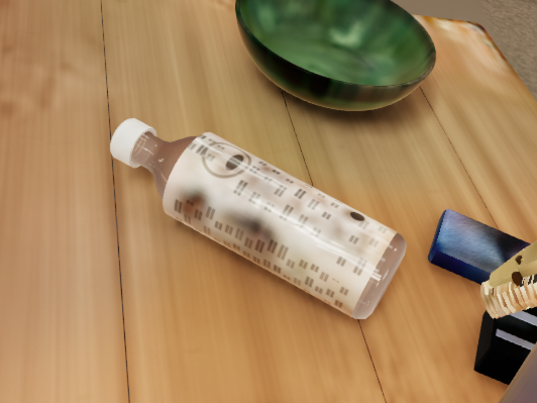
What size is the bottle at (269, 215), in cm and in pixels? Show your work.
True size ~ 20.1 cm
Opposite edges: (136, 142), (389, 282)
Size in the image = sqrt((389 - 136)**2 + (282 - 142)**2) = 289 px
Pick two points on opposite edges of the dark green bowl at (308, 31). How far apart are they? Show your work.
True size ~ 18.4 cm
Opposite edges: (235, 10), (428, 75)
Size in the image = sqrt((428 - 235)**2 + (75 - 10)**2) = 204 px
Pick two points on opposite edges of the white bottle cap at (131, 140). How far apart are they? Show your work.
True size ~ 3.0 cm
Opposite edges: (121, 160), (141, 122)
Size in the image = sqrt((141 - 121)**2 + (160 - 122)**2) = 43 px
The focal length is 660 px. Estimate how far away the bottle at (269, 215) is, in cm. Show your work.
Depth = focal length * true size / size in the image = 660 * 20.1 / 289 = 45.9 cm
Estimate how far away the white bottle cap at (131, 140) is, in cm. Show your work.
Depth = focal length * true size / size in the image = 660 * 3.0 / 43 = 46.0 cm
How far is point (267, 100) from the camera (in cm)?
60.6
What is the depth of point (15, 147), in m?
0.48
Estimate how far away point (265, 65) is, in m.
0.57
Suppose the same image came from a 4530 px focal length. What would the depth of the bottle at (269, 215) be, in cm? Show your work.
Depth = focal length * true size / size in the image = 4530 * 20.1 / 289 = 315.1 cm
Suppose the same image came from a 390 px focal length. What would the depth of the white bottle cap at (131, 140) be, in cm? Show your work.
Depth = focal length * true size / size in the image = 390 * 3.0 / 43 = 27.2 cm
